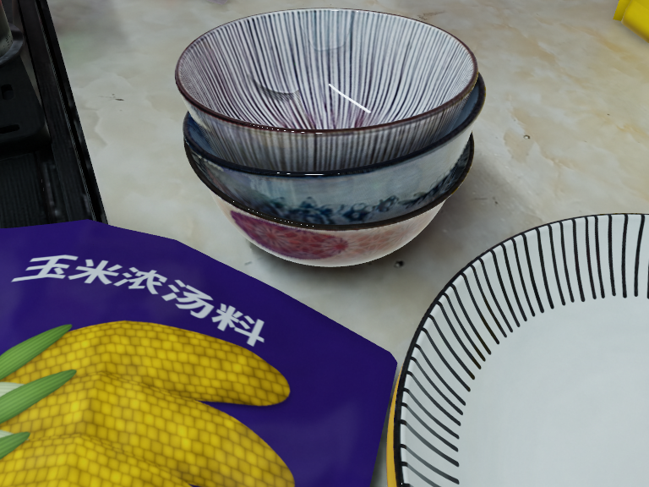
The camera is separated from the floral bowl at pixel (286, 243) by 0.235 meters.
The spot at (111, 327) lies at a distance from the floral bowl at pixel (286, 243) of about 0.070 meters.
The estimated depth of the spot at (111, 327) from the camera is 0.227 meters.
In the real scene, the spot at (575, 243) and the spot at (440, 280) are separated by 0.062 meters, point to point.
The camera is separated from the spot at (440, 280) by 0.280 meters.
The camera sees the spot at (466, 367) at a depth of 0.213 meters.
Relative to the camera, the spot at (575, 243) sits at a depth of 0.238 meters.
In camera coordinates, the spot at (395, 177) has a depth of 0.207 meters.
